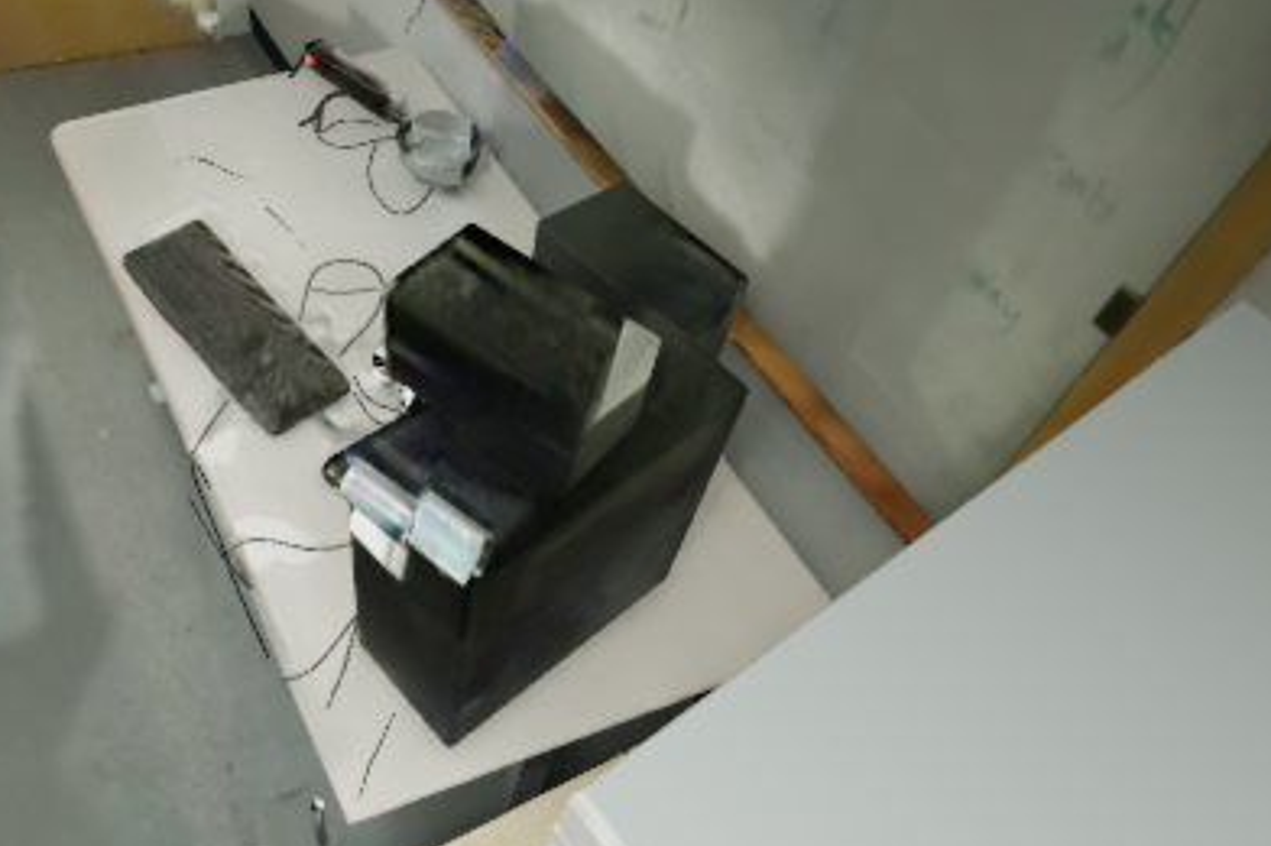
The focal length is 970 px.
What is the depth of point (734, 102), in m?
1.302
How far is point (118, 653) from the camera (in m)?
1.926
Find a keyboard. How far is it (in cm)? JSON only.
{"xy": [199, 296], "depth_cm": 155.3}
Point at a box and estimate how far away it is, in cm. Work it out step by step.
Position in the image: (494, 374)
Opposite edges: (401, 272), (628, 427)
Apparent span = √((628 - 401)² + (427 - 272)²) = 275 px
Physical span ≈ 26.2 cm
Depth = focal length × physical span / apparent span = 970 × 26.2 / 275 = 92.4 cm
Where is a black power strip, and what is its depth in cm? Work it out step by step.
Position in the image: (374, 102)
Opposite edges: (304, 47), (408, 116)
Apparent span = √((408 - 304)² + (116 - 47)²) = 125 px
Physical span ≈ 24.9 cm
Depth = focal length × physical span / apparent span = 970 × 24.9 / 125 = 193.2 cm
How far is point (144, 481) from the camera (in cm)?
216.4
